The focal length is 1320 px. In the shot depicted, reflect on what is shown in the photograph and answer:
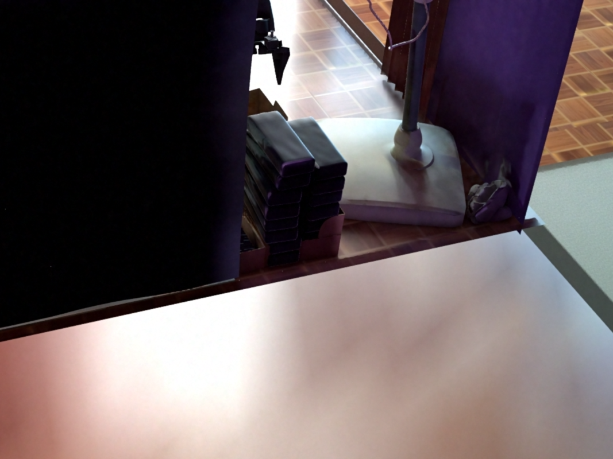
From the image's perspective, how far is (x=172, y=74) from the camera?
7.907 ft

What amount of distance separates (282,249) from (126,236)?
368mm

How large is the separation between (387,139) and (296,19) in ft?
2.269

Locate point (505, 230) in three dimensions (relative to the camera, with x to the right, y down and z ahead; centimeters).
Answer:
(45.5, 0.2, 301.8)

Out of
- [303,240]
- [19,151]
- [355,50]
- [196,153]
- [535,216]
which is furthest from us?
[355,50]

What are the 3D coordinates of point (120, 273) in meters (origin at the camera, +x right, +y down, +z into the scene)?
(-0.373, 0.090, 2.645)

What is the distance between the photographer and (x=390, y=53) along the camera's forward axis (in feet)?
11.235

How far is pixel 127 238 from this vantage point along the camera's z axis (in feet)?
8.532

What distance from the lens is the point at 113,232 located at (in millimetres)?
2578

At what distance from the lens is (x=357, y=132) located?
10.362 ft

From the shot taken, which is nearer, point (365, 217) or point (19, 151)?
point (19, 151)

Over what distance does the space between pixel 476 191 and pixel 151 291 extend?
0.821 m

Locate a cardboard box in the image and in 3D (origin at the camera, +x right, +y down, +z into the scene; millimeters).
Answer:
(322, 248), at (34, 42, 2850)

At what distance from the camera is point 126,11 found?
2280mm

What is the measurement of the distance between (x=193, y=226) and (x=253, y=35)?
438 mm

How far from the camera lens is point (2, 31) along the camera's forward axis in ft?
7.227

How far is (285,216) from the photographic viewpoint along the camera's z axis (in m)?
2.728

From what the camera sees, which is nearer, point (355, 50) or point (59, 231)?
point (59, 231)
